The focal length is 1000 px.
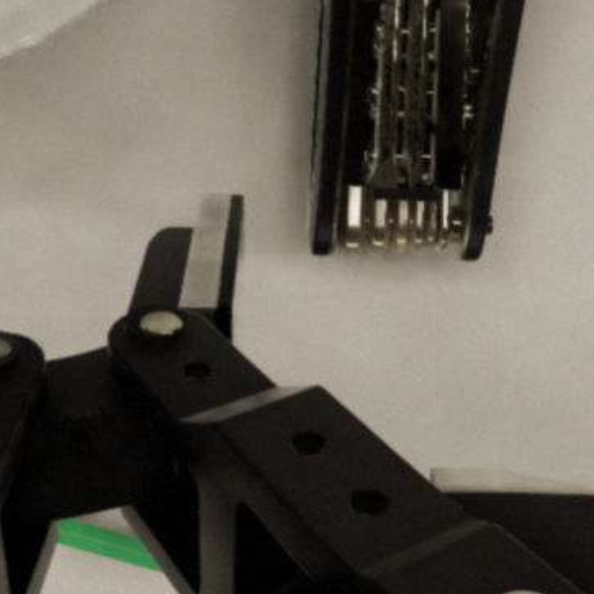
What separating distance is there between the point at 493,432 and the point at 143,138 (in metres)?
0.134

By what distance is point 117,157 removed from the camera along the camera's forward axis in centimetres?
25.7

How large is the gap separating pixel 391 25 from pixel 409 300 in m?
0.090

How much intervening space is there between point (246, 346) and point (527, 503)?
7.63 inches

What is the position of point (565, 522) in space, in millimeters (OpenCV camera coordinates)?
(24, 20, 92)

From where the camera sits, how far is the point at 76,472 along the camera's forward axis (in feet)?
0.369

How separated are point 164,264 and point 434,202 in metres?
0.117

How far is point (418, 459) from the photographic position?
0.996 feet

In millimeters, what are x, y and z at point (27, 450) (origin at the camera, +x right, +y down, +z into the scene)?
(-29, 17, 109)

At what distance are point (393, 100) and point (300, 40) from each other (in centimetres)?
4.1

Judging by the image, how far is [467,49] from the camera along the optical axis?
21.8 cm

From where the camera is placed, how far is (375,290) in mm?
276

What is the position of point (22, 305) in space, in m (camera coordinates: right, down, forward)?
(-0.077, 0.002, 0.278)

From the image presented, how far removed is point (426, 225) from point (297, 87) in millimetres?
47

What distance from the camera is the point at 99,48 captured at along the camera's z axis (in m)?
0.242

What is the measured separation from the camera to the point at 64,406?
11.0cm

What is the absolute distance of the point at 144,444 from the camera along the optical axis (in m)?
0.114

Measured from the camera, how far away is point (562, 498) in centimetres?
9.5
